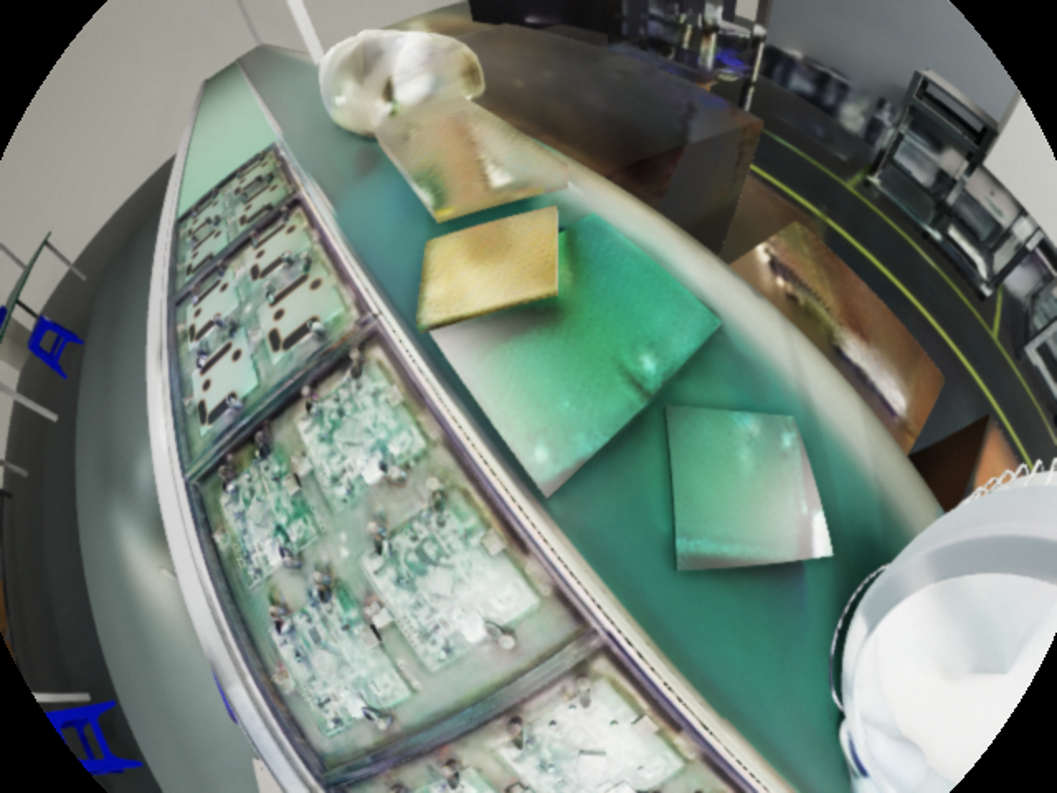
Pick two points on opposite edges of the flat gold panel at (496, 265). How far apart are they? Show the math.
True span ~ 12.2 cm
Edge pixels: (419, 288), (558, 248)
Span in pixels = sqrt((558 - 419)**2 + (288 - 248)**2) = 145 px
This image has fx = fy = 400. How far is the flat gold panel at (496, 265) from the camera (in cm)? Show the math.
Distance = focal length * true span / span in pixels = 400 * 12.2 / 145 = 33.7 cm
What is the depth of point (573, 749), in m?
0.195
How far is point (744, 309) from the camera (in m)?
0.311
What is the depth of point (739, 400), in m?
0.280
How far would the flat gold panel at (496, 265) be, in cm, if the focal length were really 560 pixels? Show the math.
Distance = focal length * true span / span in pixels = 560 * 12.2 / 145 = 47.1 cm
